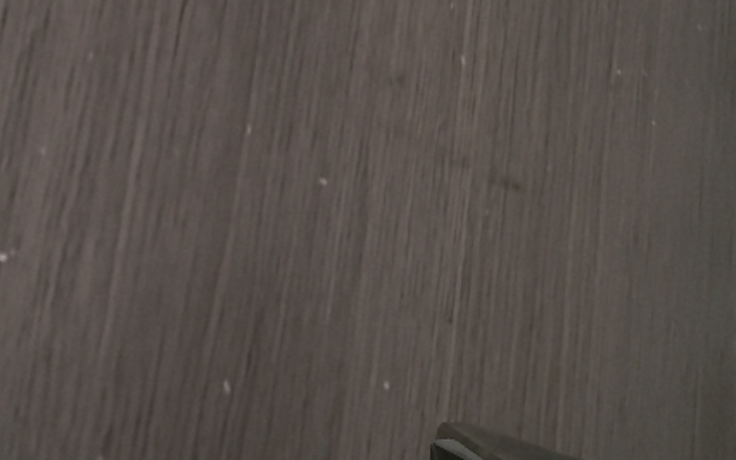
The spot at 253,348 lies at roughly 26.7 centimetres from the camera.
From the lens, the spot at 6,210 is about 22.9 centimetres away.
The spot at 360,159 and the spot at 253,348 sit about 5.5 centimetres from each other.
